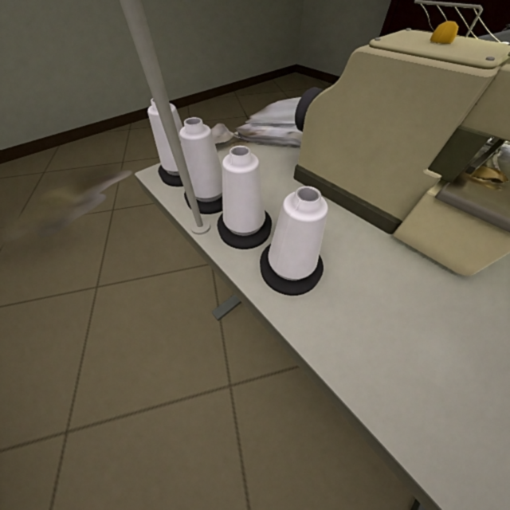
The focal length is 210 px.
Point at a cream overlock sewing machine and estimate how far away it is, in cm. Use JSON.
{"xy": [385, 99], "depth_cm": 24.7}
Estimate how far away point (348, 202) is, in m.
0.355
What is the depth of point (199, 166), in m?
0.308
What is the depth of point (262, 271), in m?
0.281
